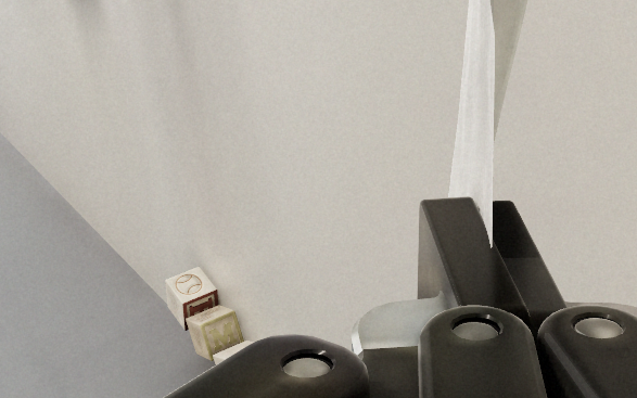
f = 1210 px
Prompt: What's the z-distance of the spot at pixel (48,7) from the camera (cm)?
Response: 105.9 cm.

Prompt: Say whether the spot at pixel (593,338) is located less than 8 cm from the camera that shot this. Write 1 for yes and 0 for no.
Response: 0

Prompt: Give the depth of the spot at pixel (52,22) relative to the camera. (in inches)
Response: 41.9 in.

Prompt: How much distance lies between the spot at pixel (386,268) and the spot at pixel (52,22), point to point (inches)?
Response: 20.6 in.

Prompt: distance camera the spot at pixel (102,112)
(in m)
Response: 1.025 m.

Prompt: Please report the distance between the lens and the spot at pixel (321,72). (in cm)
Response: 64.9 cm.

